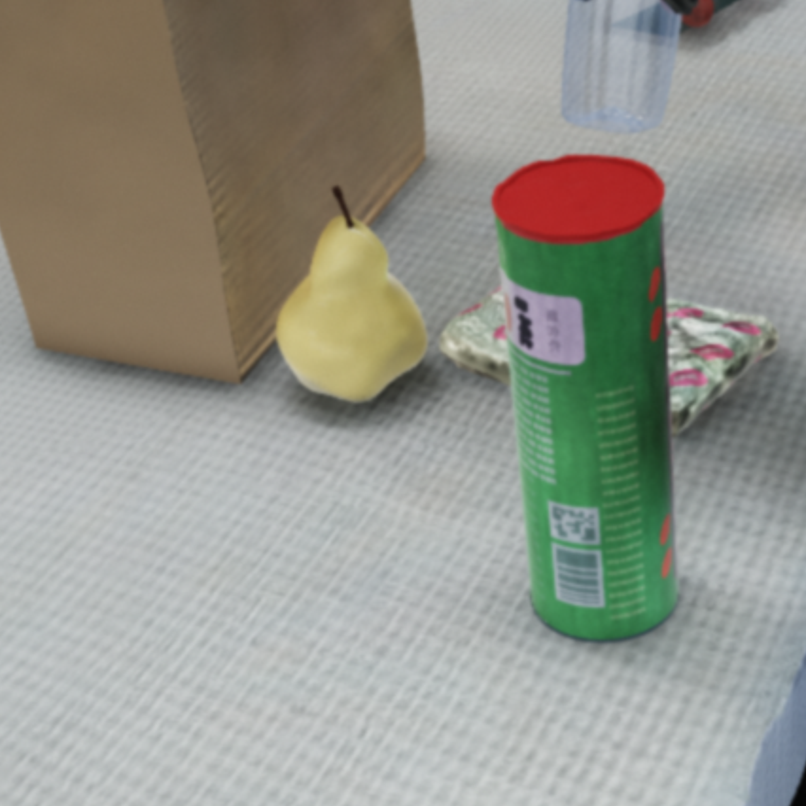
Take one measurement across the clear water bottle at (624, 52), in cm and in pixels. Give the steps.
Real size ≈ 6.2 cm
Opposite edges: (566, 43), (675, 61)
Size in pixels = √((675 − 566)² + (61 − 43)²) = 110 px
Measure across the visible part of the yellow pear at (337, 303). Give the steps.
Real size ≈ 7.1 cm
Opposite edges: (280, 347), (387, 266)
Size in pixels = √((387 − 280)² + (347 − 266)²) = 134 px
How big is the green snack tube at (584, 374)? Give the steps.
Real size ≈ 21.1 cm
Opposite edges: (576, 155), (595, 642)
Size in pixels = √((595 − 576)² + (642 − 155)²) = 487 px
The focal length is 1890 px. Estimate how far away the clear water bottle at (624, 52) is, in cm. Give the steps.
Distance = focal length × real size ÷ size in pixels = 1890 × 6.2 ÷ 110 = 106.5 cm
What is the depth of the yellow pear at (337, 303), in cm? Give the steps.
Distance = focal length × real size ÷ size in pixels = 1890 × 7.1 ÷ 134 = 100.1 cm
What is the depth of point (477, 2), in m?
1.447
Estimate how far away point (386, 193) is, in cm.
117.6
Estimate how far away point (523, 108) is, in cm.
127.7
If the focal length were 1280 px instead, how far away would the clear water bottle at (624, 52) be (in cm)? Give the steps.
Distance = focal length × real size ÷ size in pixels = 1280 × 6.2 ÷ 110 = 72.1 cm
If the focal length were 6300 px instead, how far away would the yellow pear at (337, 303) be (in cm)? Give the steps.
Distance = focal length × real size ÷ size in pixels = 6300 × 7.1 ÷ 134 = 333.8 cm
